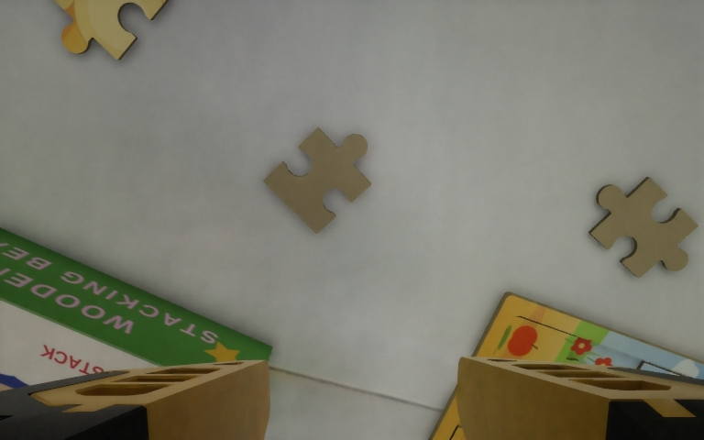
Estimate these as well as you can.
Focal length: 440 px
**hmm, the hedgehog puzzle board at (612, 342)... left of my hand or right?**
right

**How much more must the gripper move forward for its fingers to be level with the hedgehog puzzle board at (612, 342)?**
approximately 14.7 centimetres

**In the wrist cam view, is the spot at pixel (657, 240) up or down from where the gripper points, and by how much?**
1.0 centimetres up

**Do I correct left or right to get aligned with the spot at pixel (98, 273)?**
left

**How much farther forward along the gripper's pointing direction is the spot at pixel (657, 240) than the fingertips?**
approximately 14.1 centimetres

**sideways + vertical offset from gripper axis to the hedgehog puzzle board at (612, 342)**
15.3 centimetres right, then 5.4 centimetres down

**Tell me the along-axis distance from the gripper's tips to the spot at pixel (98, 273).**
approximately 14.6 centimetres

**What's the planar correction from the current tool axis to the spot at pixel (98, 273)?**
15.1 centimetres left, then 1.1 centimetres down

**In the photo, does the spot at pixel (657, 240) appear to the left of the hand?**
no

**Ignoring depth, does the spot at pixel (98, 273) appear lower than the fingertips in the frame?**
no

